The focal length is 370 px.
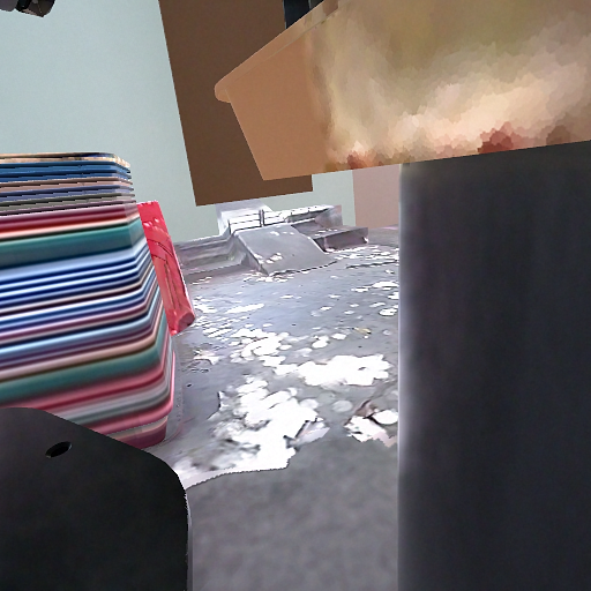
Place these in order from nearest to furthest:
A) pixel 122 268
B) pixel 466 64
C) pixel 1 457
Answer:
pixel 466 64 → pixel 1 457 → pixel 122 268

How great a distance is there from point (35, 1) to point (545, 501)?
57.8cm

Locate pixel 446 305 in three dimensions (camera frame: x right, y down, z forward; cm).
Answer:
(8.4, 0.5, 20.9)

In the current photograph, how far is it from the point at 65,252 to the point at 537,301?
63.8 centimetres

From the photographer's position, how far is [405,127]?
166 millimetres

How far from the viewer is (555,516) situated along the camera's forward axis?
0.19 metres

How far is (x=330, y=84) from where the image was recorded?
0.19 m

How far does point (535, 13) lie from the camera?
0.363ft

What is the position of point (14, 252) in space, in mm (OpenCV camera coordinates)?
(-429, -66, 571)

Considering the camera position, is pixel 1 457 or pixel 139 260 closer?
pixel 1 457

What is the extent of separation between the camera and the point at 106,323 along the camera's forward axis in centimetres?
63.0

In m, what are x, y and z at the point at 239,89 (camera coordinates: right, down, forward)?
(-0.039, -0.142, 0.258)

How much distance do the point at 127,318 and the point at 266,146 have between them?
479 millimetres

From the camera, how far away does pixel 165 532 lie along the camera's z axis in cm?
14.8

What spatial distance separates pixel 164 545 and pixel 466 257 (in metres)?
0.18

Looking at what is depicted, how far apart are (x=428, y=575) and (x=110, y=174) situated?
660mm

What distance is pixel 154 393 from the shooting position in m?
0.68

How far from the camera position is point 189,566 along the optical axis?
0.14 meters

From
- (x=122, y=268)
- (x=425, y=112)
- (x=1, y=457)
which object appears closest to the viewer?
(x=425, y=112)

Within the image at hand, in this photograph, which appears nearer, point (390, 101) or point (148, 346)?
point (390, 101)

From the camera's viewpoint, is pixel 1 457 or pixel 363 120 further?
pixel 1 457

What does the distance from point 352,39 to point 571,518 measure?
0.25m

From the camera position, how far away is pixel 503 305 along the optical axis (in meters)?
0.18
